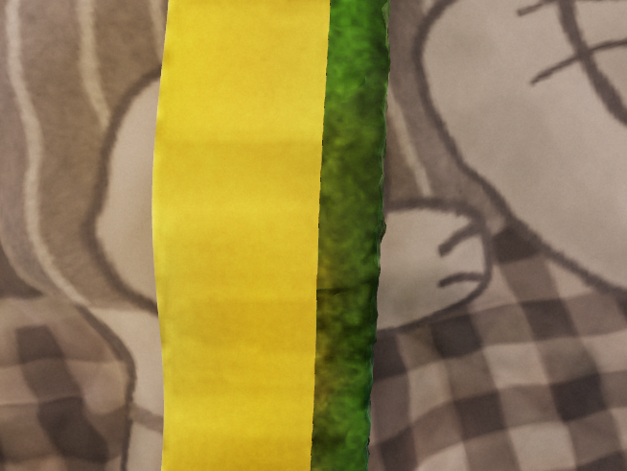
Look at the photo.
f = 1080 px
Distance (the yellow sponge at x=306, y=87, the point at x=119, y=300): 9.5 centimeters
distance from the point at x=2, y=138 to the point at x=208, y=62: 9.0 centimeters
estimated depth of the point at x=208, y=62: 14.0 centimeters
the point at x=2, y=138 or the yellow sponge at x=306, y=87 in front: the yellow sponge at x=306, y=87
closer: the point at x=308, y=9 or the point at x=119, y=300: the point at x=308, y=9
